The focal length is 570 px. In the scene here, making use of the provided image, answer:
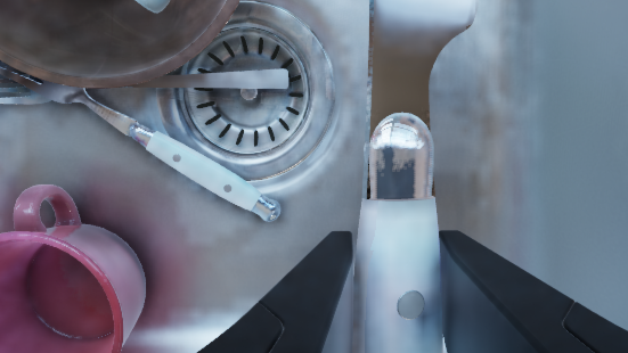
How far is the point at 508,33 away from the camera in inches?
12.78

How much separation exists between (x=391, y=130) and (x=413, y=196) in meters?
0.01

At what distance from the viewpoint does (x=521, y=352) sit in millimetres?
68

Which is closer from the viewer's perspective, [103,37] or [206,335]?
[103,37]

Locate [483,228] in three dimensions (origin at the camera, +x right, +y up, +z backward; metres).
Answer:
(0.104, -0.032, -0.350)

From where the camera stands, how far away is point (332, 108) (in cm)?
36.0

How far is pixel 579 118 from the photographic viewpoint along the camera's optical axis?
0.886ft

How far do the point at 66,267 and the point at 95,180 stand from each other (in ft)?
0.19

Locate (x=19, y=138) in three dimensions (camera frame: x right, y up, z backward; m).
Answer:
(-0.182, 0.024, -0.359)

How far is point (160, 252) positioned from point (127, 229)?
0.03 m

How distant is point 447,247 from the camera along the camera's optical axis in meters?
0.10

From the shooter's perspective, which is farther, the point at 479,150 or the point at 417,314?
the point at 479,150

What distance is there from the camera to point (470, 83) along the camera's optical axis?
340 millimetres

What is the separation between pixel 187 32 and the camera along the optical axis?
12.95 inches

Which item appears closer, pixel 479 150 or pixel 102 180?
pixel 479 150

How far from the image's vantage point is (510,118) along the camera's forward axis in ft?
1.08

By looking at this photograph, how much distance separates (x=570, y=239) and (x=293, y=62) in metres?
0.20
